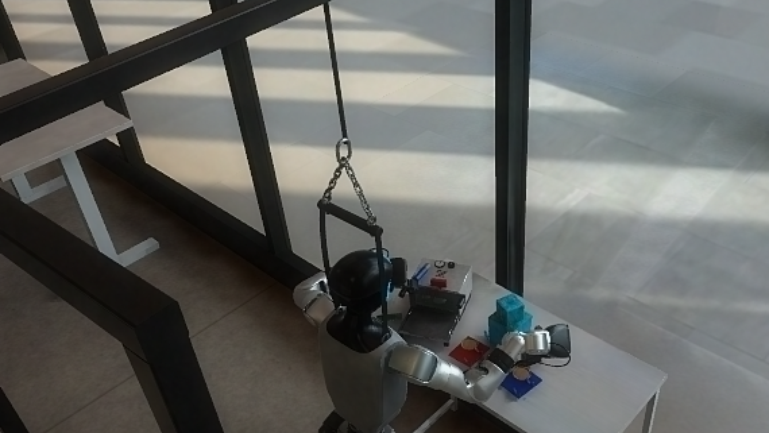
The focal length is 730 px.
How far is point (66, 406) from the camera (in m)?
2.959
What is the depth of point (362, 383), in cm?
164.9
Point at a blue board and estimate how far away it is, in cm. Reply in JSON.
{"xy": [520, 385], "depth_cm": 195.7}
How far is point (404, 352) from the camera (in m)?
1.610
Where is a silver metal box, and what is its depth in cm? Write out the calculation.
Position in the image: (441, 313)
Edges: (425, 338), (442, 260)
Apparent size = sqrt((442 - 425)^2 + (338 - 260)^2) = 80 px
Actual size ≈ 24.9 cm
Depth = focal length * actual size / apparent size = 730 * 24.9 / 80 = 227.2 cm
